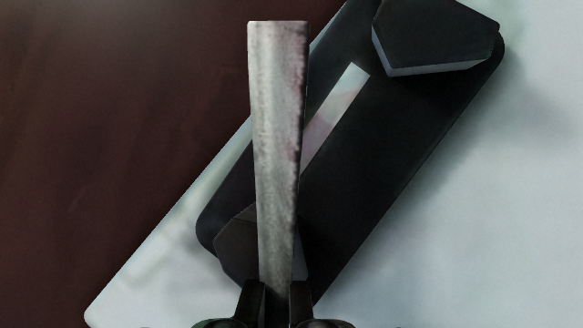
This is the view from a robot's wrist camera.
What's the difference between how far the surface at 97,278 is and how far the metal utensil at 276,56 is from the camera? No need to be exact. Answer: 9 centimetres.
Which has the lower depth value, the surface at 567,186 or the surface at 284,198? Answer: The surface at 284,198.
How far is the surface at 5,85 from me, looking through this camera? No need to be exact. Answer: 25 centimetres.
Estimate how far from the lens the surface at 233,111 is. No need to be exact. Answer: 23 centimetres.
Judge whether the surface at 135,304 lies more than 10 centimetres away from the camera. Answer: Yes.
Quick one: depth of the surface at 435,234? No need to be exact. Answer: 21 centimetres.
